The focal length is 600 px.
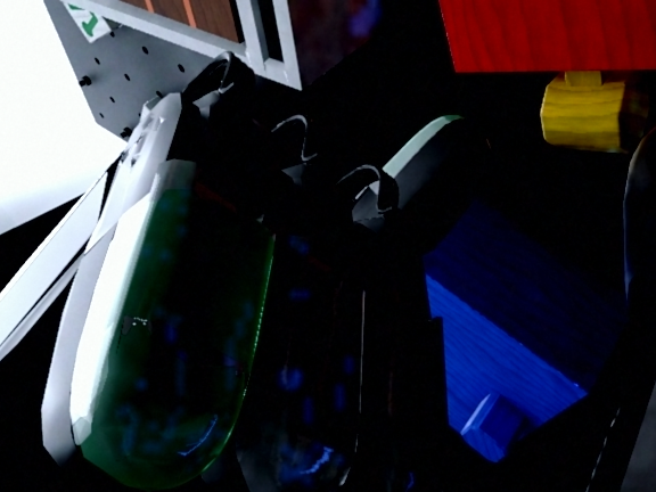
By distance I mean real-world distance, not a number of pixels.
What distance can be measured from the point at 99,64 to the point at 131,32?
6.5 cm

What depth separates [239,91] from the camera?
0.275 ft

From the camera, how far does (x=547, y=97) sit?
0.431ft

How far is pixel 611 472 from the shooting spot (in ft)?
0.23

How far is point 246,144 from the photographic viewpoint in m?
0.08

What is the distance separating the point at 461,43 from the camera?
0.13 metres

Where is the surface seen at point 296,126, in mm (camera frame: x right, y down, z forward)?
(-6, -22, 109)

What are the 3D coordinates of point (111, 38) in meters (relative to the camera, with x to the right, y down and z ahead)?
(-0.128, -0.123, 0.356)

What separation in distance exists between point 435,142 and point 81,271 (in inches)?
3.48

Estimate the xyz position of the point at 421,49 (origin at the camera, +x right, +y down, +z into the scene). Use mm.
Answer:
(34, -70, 211)

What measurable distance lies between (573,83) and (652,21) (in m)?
0.02

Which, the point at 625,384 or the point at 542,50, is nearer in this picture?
the point at 542,50

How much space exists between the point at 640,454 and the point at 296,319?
0.143 feet

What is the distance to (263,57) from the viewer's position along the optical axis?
197 millimetres

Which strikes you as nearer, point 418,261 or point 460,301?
point 418,261

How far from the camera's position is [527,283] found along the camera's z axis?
0.715 feet

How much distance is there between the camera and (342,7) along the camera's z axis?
0.19m

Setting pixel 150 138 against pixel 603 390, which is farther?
pixel 603 390

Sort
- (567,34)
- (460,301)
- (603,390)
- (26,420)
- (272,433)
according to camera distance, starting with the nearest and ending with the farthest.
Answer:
(272,433)
(26,420)
(567,34)
(460,301)
(603,390)

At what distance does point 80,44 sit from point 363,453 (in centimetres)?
38.5

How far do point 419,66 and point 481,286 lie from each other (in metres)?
0.08

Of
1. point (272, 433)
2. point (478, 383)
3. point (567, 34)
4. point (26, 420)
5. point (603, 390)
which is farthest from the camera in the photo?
point (603, 390)

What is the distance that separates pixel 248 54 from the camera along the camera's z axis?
200 mm
